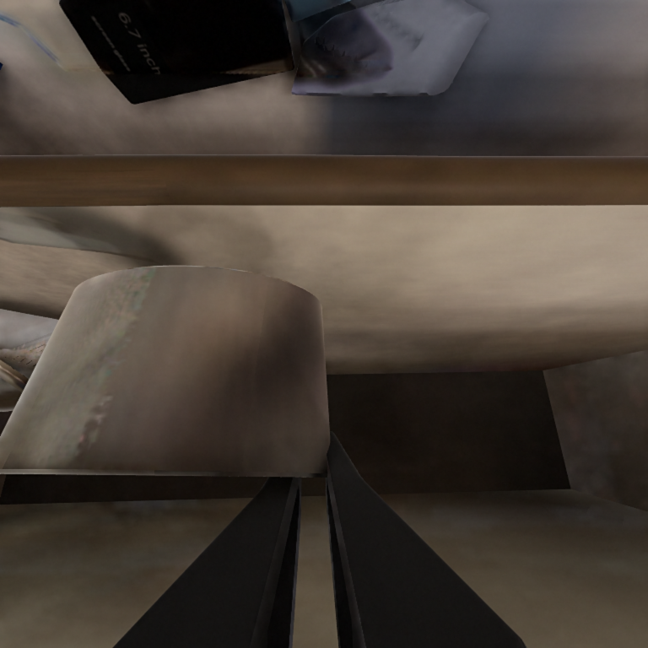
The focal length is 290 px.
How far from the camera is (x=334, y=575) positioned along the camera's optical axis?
79 mm

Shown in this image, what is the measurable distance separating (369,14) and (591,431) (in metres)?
0.684

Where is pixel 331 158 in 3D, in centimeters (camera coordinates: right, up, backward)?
(0.3, 6.4, -11.4)

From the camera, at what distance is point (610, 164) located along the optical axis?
0.381ft

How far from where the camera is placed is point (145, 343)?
0.216ft

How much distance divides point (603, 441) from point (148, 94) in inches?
31.73

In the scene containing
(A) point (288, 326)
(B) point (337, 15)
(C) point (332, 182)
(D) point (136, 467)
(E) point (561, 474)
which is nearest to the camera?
(D) point (136, 467)

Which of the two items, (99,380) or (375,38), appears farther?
(375,38)

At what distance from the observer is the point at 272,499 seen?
2.74 inches

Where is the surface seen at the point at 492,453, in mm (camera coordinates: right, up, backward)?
(333, -256, -583)

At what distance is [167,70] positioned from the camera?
274 millimetres

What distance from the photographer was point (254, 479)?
0.562m

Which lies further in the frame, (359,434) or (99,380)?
(359,434)

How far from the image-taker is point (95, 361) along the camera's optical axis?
0.212 ft

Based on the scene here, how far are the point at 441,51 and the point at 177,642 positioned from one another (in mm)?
364

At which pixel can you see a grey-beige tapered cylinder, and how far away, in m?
[126,357], 0.064 m

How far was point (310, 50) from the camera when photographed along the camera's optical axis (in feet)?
0.840

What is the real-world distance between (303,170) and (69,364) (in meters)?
0.095
